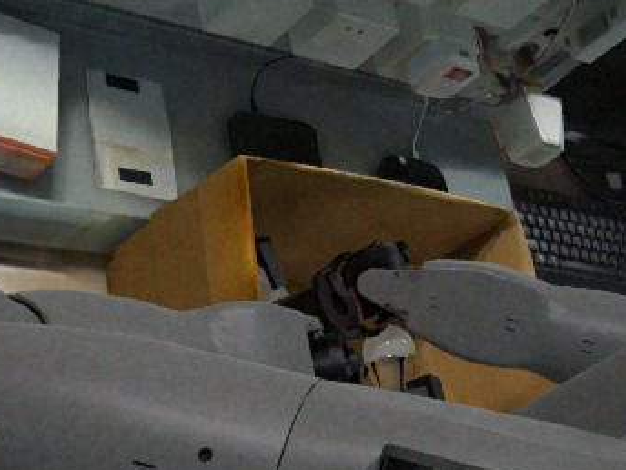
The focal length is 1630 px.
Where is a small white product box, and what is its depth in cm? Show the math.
Position in the image: (13, 51)
Edge pixels: (5, 173), (14, 18)
Apparent size = sqrt((14 - 5)^2 + (173 - 18)^2) = 155 px
True size ≈ 15.8 cm
Distance = focal length * true size / apparent size = 1630 * 15.8 / 155 = 166.2 cm
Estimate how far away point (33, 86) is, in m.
1.606
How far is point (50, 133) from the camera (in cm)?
159.2
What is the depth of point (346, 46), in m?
1.817
